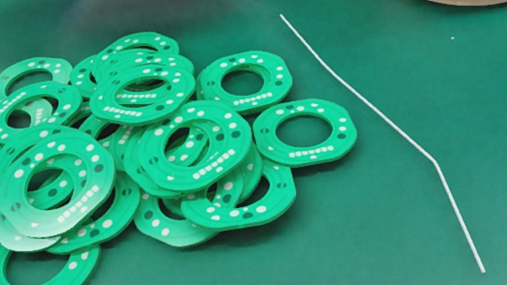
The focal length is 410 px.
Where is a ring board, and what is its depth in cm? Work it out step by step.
Location: (22, 219)
Endpoints: (12, 224), (101, 144)
Size in the image = sqrt((101 - 12)^2 + (224 - 144)^2) = 120 px
Real size: about 4.0 cm
Distance from the camera = focal length * real size / size in the image = 410 * 4.0 / 120 = 13.7 cm
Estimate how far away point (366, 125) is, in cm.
17.3
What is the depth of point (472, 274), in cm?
13.1
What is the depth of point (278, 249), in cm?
14.1
